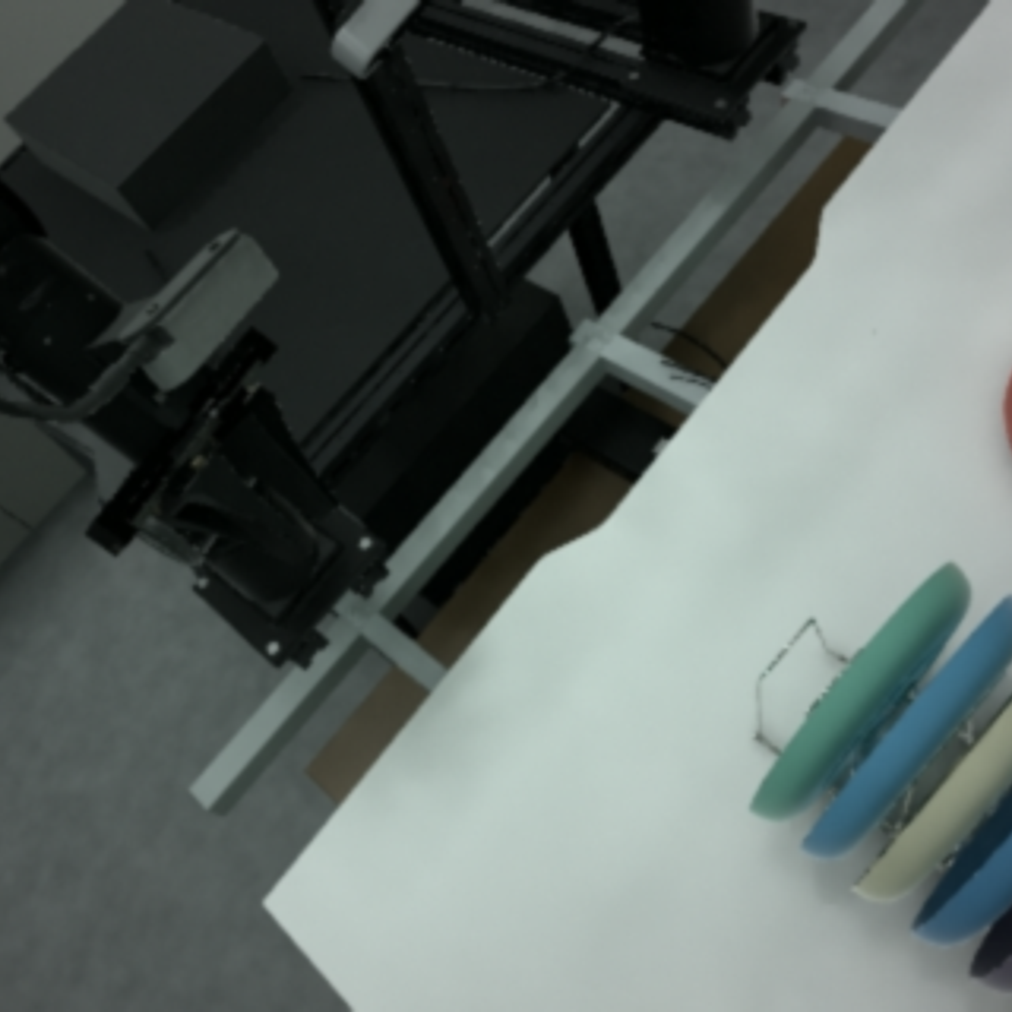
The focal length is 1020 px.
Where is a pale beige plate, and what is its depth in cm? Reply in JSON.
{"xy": [940, 826], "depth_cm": 51.8}
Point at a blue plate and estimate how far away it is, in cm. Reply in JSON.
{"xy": [864, 811], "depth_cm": 54.6}
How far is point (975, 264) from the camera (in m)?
0.861
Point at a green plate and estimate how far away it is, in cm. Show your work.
Pixel: (798, 773)
Edges: (767, 818), (964, 573)
Size in pixels = sqrt((964 - 767)^2 + (818 - 573)^2) = 314 px
Real size ≈ 18.2 cm
Depth = focal length * real size / size in pixels = 1020 * 18.2 / 314 = 59.1 cm
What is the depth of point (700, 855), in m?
0.715
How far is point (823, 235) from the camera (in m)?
0.925
